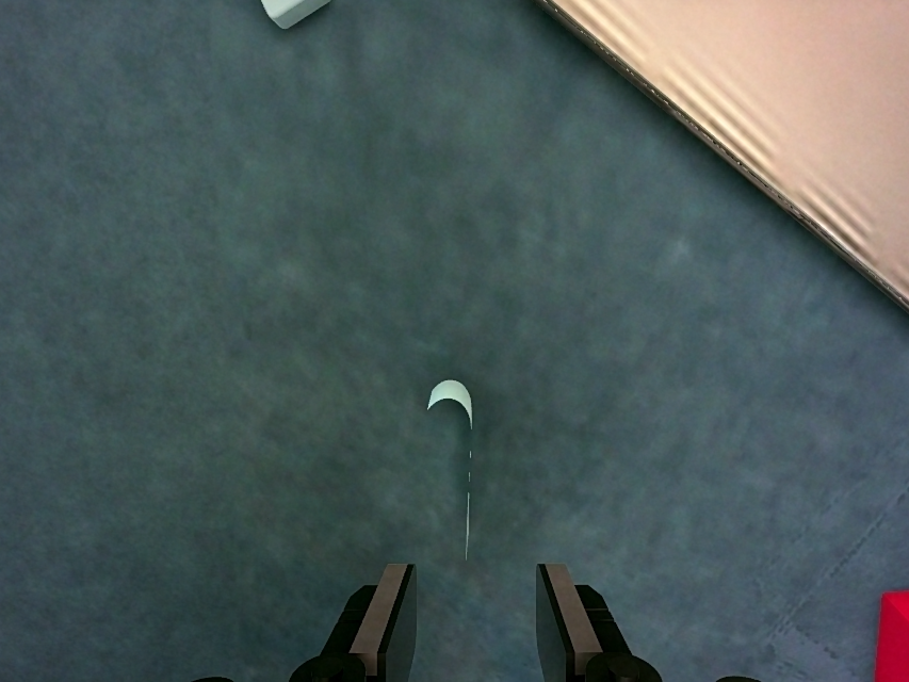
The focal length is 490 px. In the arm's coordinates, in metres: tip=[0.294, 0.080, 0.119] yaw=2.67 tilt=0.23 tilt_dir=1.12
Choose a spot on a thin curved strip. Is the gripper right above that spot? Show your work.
Thin curved strip: at (451, 390)
Going straight down, the gripper lands at: (475, 464)
Offset right in the picture ≈ -0.008 m
Offset up in the picture ≈ 0.034 m
Picture right, in the arm's axes = (cos(yaw), sin(yaw)) = (cos(2.67), sin(2.67)) = (-0.891, 0.454)
Picture up, in the arm's axes = (-sin(yaw), cos(yaw)) = (-0.454, -0.891)
Move = offset right * picture right + offset up * picture up = -0.008 * (-0.891, 0.454) + 0.034 * (-0.454, -0.891) = (-0.008, -0.034) m
Target = tip + move = (0.294, 0.080) + (-0.008, -0.034) = (0.286, 0.046) m
Length of the move = sqrt((-0.008)^2 + (-0.034)^2) = 0.035 m
Lined up (within 0.02 m)? 0.035 >= 0.02, so no
